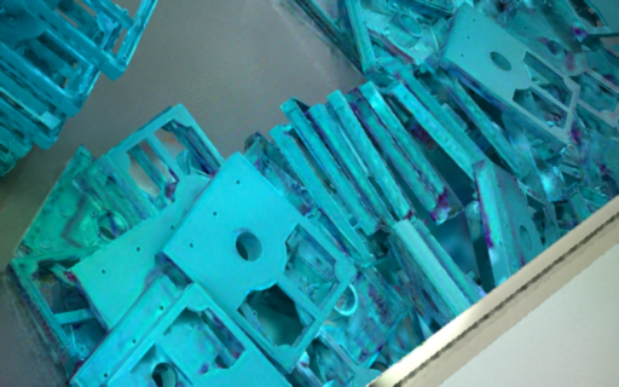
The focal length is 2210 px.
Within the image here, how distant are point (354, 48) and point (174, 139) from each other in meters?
0.214

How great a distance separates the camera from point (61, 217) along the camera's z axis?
140.5 centimetres

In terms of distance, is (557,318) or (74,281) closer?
(557,318)

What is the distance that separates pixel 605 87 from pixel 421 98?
0.895ft

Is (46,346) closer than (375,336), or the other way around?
(46,346)

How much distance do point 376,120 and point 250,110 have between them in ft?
0.303

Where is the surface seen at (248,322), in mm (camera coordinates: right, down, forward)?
(-38, 81, 1386)

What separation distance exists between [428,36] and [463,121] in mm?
113

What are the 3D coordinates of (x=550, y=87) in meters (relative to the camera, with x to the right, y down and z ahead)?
(0.189, -0.083, 1.734)

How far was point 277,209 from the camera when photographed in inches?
56.29

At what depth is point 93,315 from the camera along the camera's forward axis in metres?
1.353

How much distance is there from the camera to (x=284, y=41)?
5.417 ft

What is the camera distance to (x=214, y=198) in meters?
1.404

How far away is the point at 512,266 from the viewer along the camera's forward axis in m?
1.516

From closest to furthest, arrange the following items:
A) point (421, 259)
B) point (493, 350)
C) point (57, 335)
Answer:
point (493, 350)
point (57, 335)
point (421, 259)

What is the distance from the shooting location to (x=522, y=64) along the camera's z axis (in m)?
1.680

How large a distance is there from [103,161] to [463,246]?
0.366 meters

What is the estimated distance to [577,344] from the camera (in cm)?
114.5

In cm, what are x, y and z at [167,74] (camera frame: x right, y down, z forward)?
(-9.9, -8.3, 154.9)

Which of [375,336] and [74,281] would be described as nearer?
[74,281]

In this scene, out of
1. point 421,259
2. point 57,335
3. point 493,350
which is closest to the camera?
point 493,350

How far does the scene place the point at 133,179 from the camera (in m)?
1.411

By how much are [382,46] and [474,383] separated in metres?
0.620
